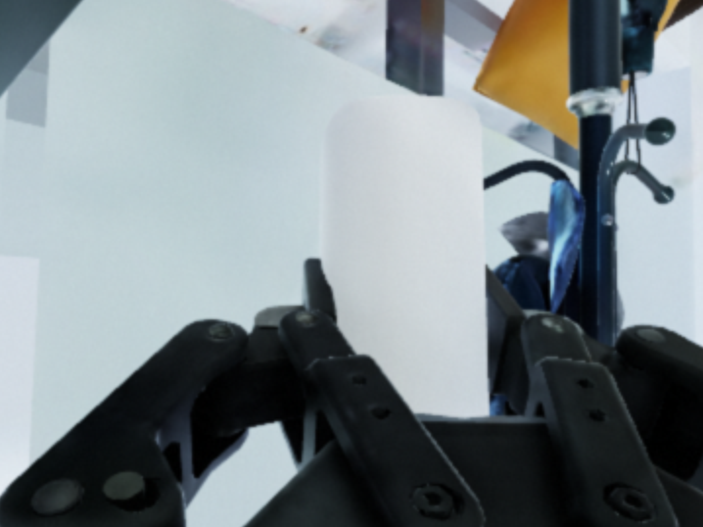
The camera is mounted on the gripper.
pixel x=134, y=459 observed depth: 8.0 centimeters
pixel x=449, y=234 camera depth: 14.1 centimeters
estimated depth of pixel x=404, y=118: 14.4 centimeters
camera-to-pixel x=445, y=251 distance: 14.0 centimeters
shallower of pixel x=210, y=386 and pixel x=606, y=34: Pixel x=210, y=386
